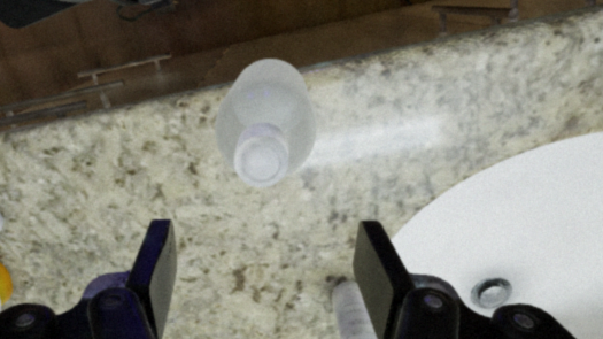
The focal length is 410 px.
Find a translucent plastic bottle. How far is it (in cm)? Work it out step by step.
Pixel: (275, 85)
Edges: (218, 110), (316, 122)
Size in the image = √((316 - 218)² + (122 - 110)²) = 99 px
Physical size ≈ 5.5 cm
Depth = focal length · physical size / size in the image = 410 · 5.5 / 99 = 22.8 cm
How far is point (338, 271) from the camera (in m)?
0.407
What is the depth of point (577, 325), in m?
0.570
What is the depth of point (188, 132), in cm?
35.0
